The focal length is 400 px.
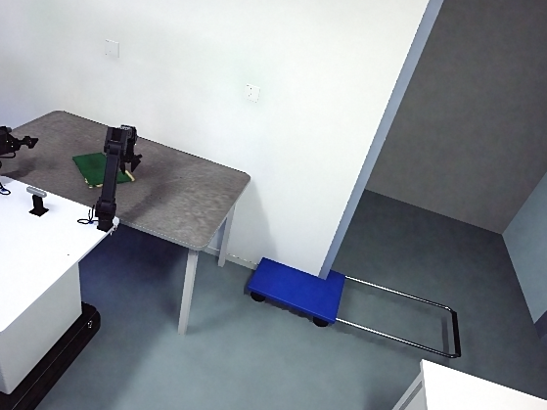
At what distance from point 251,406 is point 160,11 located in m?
2.153

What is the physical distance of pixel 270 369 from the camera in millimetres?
2316

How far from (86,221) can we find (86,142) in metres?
0.760

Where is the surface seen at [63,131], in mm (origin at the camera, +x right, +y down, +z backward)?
(-1284, -448, -2454)

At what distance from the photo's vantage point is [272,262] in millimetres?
2834

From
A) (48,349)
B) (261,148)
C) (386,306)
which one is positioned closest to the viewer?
(48,349)

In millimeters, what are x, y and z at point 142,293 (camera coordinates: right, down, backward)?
(-831, 558, -2548)

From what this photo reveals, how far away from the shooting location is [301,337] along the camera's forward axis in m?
2.548

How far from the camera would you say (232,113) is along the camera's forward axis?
7.713ft

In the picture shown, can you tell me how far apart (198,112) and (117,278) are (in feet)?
3.889

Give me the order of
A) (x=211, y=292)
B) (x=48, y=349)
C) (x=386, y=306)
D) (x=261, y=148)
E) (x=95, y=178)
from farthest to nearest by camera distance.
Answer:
(x=386, y=306) > (x=211, y=292) > (x=261, y=148) > (x=95, y=178) > (x=48, y=349)

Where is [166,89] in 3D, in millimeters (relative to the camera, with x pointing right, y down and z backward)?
(-632, -684, -2383)

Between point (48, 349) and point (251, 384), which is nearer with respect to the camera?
point (48, 349)

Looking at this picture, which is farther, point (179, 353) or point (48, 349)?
point (179, 353)

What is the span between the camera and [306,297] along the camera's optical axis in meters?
2.636

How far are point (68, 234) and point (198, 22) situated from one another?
1.258 metres

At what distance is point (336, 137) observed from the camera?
2.262 meters

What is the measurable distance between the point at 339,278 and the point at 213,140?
129.5cm

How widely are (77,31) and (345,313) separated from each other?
2.448 meters

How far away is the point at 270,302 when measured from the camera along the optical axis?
2718mm

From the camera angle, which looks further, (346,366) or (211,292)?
(211,292)

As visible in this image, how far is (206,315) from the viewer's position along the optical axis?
2519mm

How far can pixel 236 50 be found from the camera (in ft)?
7.078
